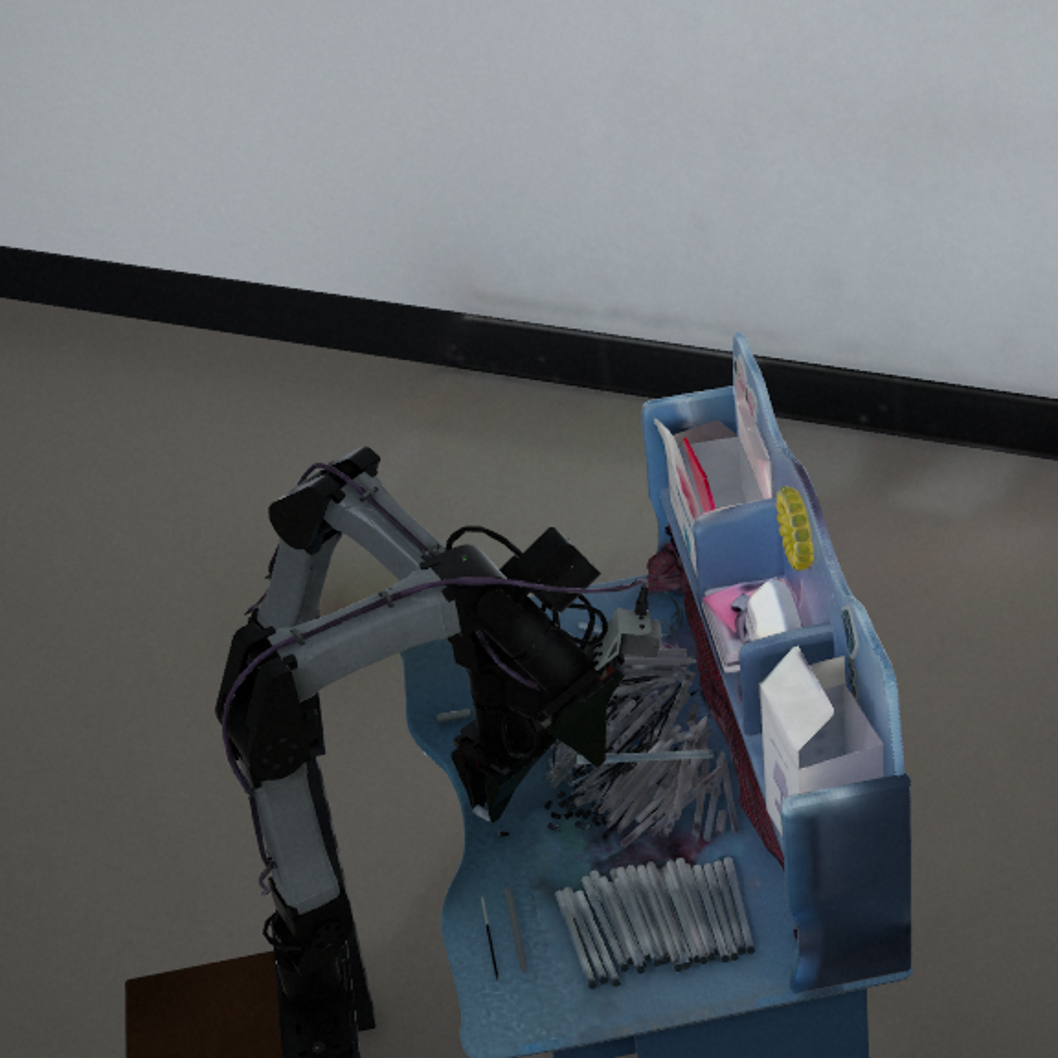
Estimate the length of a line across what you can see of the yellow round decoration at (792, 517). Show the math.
Actual span ≈ 9.3 cm
Edges: (786, 486), (802, 569)
Span in pixels = √((802 - 786)² + (569 - 486)²) = 85 px
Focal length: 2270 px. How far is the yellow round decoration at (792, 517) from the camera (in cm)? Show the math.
Depth = focal length × actual span / span in pixels = 2270 × 9.3 / 85 = 248.4 cm
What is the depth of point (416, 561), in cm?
246.0
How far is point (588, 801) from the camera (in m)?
2.655
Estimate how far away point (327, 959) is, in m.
2.373
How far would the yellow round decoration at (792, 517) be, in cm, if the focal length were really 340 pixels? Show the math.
Depth = focal length × actual span / span in pixels = 340 × 9.3 / 85 = 37.2 cm
